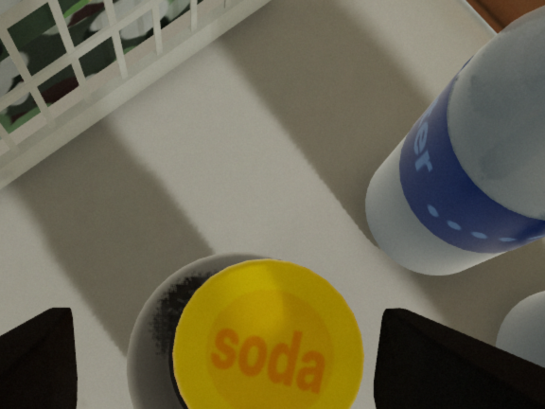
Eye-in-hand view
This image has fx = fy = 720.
end effector lateral offset to point (41, 131): left 6 cm
point (41, 131) range from camera: 28 cm
gripper tip distance to point (182, 9): 23 cm
fingertip-to-point (201, 16) distance: 23 cm
